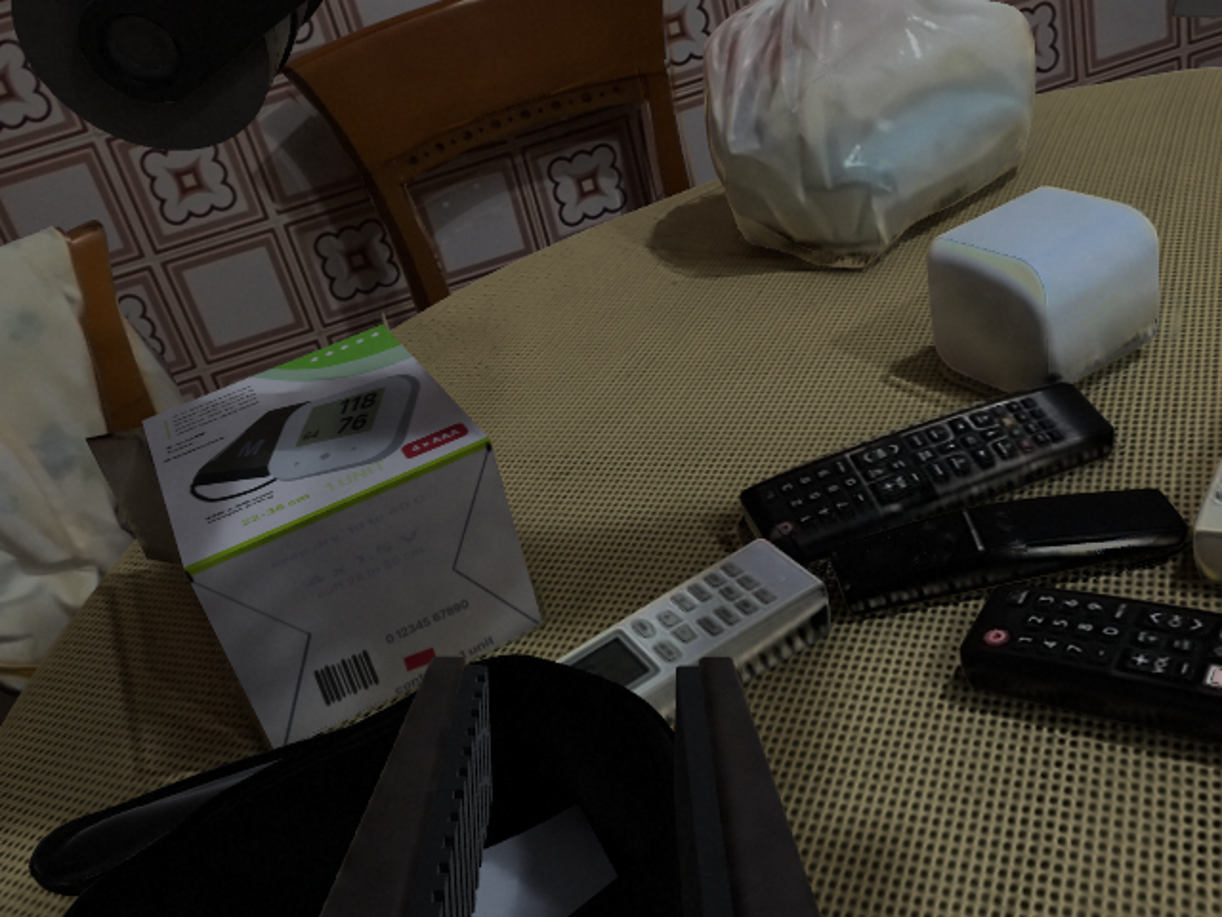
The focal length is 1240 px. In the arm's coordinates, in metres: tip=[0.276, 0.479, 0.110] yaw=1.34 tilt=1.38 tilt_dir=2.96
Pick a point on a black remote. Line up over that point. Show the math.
Black remote: at (1098, 679)
Going straight down, the gripper lands: below the picture
Gap right in the picture ≈ 0.124 m
Gap up in the picture ≈ 0.197 m
Picture right, in the arm's axes = (cos(yaw), sin(yaw)) = (cos(1.34), sin(1.34)) = (0.229, 0.973)
Picture up, in the arm's axes = (-sin(yaw), cos(yaw)) = (-0.973, 0.229)
Move = gap right × picture right + gap up × picture up = 0.124 × (0.229, 0.973) + 0.197 × (-0.973, 0.229) = (-0.163, 0.166) m
New position = tip + move = (0.276, 0.479) + (-0.163, 0.166) = (0.113, 0.645) m
Distance to move = √((-0.163)² + 0.166²) = 0.233 m
Lined up before moving (within 0.02 m)? 0.233 ≥ 0.02, so no
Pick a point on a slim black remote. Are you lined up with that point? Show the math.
Slim black remote: at (984, 545)
Going straight down, the gripper lands: below the picture
Gap right in the picture ≈ 0.108 m
Gap up in the picture ≈ 0.281 m
Picture right, in the arm's axes = (cos(yaw), sin(yaw)) = (cos(1.34), sin(1.34)) = (0.229, 0.973)
Picture up, in the arm's axes = (-sin(yaw), cos(yaw)) = (-0.973, 0.229)
Move = gap right × picture right + gap up × picture up = 0.108 × (0.229, 0.973) + 0.281 × (-0.973, 0.229) = (-0.249, 0.169) m
New position = tip + move = (0.276, 0.479) + (-0.249, 0.169) = (0.027, 0.648) m
Distance to move = √((-0.249)² + 0.169²) = 0.301 m
Lined up (within 0.02 m)? 0.301 ≥ 0.02, so no
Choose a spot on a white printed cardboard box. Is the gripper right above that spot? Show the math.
White printed cardboard box: at (312, 511)
Going straight down, the gripper lands: below the picture
Gap right in the picture ≈ -0.148 m
Gap up in the picture ≈ 0.288 m
Picture right, in the arm's axes = (cos(yaw), sin(yaw)) = (cos(1.34), sin(1.34)) = (0.229, 0.973)
Picture up, in the arm's axes = (-sin(yaw), cos(yaw)) = (-0.973, 0.229)
Move = gap right × picture right + gap up × picture up = -0.148 × (0.229, 0.973) + 0.288 × (-0.973, 0.229) = (-0.314, -0.078) m
New position = tip + move = (0.276, 0.479) + (-0.314, -0.078) = (-0.038, 0.401) m
Distance to move = √((-0.314)² + (-0.078)²) = 0.324 m
Lined up (within 0.02 m)? 0.324 ≥ 0.02, so no
